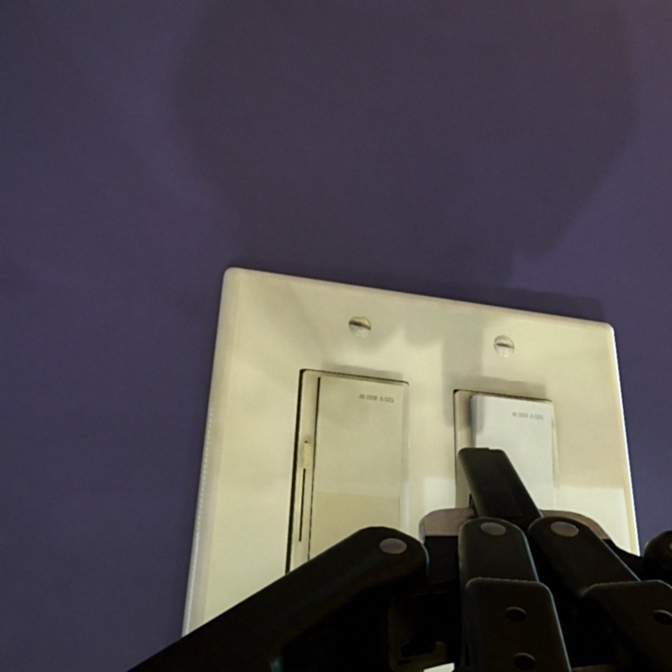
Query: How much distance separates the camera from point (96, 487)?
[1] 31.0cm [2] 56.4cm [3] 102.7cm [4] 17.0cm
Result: 4
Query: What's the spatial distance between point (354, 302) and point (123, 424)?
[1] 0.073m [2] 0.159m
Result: 1
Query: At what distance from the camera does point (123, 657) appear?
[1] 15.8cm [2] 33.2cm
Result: 1
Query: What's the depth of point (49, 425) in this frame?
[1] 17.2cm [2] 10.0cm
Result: 1
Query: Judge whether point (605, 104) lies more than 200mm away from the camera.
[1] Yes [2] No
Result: 1
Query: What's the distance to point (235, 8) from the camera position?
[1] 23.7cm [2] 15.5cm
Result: 1
